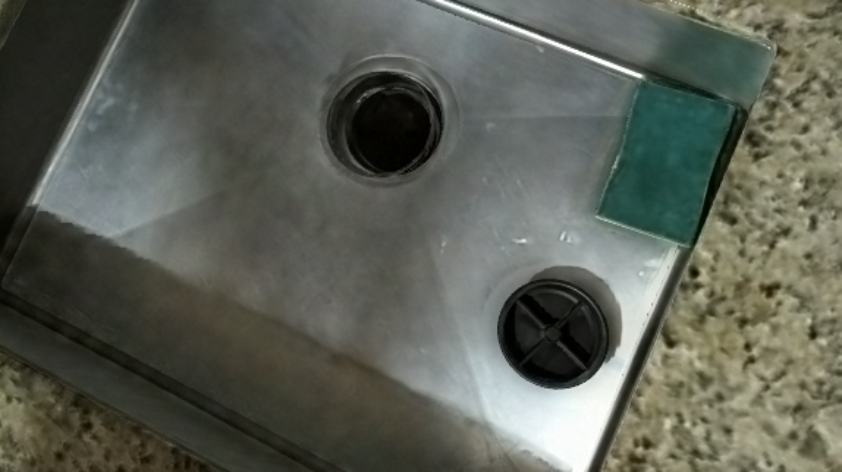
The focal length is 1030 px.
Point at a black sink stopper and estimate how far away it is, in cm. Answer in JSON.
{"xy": [558, 329], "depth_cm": 76.0}
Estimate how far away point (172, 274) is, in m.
0.86
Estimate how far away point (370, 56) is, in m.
0.88
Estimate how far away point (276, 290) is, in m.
0.84
